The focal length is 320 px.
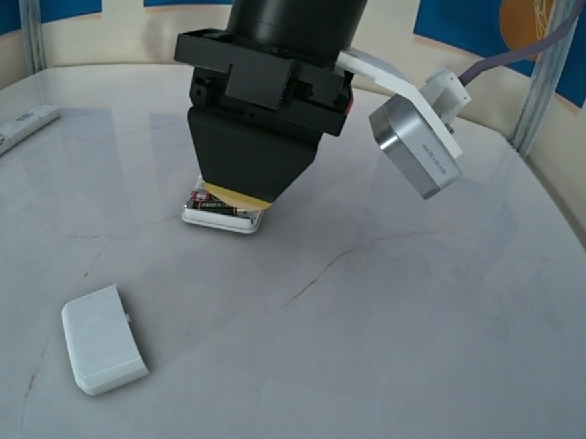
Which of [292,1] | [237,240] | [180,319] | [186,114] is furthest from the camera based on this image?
[186,114]

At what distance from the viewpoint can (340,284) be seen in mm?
186

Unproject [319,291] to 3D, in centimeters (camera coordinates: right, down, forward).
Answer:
(1.6, 4.2, 18.0)

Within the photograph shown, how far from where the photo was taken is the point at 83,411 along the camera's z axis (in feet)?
0.34

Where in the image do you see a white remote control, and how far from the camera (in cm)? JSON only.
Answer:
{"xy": [37, 115], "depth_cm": 30.3}

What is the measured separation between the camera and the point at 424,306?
7.03 inches

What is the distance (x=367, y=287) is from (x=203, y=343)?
0.334ft

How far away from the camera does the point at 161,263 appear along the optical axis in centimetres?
18.0

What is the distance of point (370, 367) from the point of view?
0.14 meters

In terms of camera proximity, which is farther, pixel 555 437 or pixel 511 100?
pixel 511 100

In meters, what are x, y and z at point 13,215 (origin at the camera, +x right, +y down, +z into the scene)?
(-0.233, -0.006, 0.190)

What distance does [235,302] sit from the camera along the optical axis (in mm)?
167

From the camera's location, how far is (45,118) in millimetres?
315

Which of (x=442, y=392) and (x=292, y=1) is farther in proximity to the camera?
(x=442, y=392)

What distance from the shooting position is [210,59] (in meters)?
0.09

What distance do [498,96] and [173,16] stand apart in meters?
0.67

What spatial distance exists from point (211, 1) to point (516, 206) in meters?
0.61

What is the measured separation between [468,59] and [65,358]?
0.67 metres
